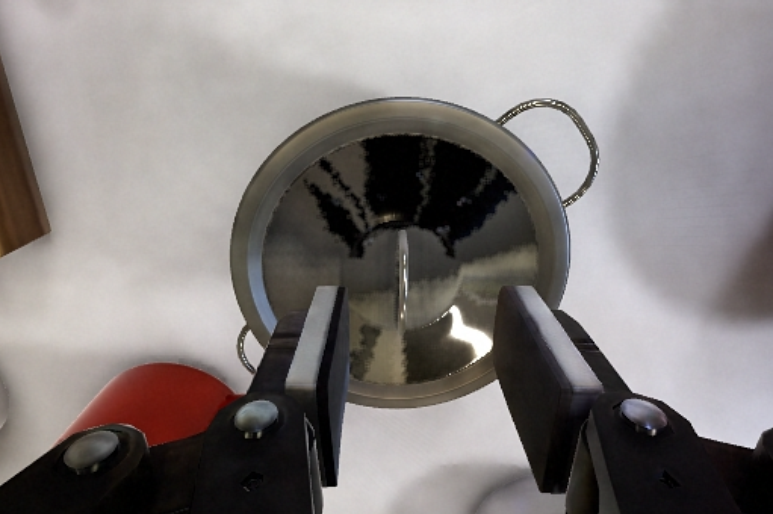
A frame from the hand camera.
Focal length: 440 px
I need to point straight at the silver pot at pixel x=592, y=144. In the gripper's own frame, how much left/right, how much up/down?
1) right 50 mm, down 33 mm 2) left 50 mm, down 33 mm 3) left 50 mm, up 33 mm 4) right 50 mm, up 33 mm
4

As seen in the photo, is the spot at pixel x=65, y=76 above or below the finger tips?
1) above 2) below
1

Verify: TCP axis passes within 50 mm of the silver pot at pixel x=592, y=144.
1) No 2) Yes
1

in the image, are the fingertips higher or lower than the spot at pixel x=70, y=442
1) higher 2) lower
1

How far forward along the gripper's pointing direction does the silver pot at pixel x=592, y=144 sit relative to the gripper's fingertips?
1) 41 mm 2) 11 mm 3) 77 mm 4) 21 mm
1

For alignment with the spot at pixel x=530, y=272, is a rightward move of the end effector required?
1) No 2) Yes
2

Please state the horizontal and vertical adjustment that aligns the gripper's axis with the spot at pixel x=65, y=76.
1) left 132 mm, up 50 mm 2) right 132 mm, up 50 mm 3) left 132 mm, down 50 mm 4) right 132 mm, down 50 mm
1

